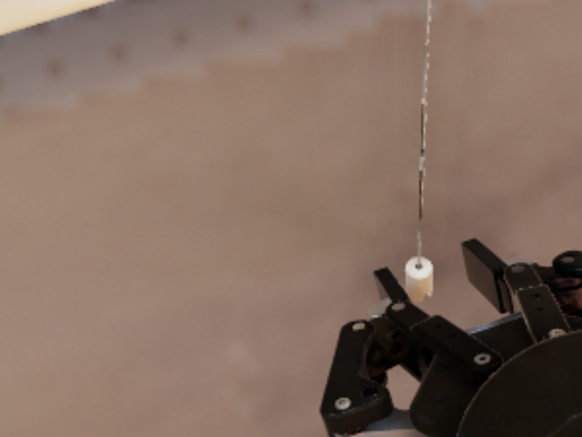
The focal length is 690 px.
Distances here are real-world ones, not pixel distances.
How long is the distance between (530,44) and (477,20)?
2.9cm

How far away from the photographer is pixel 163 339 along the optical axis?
1.142 feet

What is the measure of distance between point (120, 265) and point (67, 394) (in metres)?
0.121

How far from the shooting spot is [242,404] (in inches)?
17.52

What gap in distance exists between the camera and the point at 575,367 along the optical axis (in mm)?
177

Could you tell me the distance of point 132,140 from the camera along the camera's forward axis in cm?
23.2

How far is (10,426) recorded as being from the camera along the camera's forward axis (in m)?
0.379

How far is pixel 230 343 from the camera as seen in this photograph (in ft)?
1.220

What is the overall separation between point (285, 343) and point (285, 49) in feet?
0.694

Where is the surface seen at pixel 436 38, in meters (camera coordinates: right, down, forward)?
(0.049, -0.061, 0.234)

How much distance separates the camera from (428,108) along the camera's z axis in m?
0.262

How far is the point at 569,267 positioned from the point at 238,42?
0.155 m

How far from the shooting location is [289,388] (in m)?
0.445

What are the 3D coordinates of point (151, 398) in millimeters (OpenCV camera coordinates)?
(-82, 107, 401)

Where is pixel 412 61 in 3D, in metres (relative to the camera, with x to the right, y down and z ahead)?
(0.042, -0.054, 0.240)

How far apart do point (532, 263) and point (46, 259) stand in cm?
19.9

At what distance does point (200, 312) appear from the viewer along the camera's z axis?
33.6 cm

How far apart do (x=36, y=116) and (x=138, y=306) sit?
0.127 meters
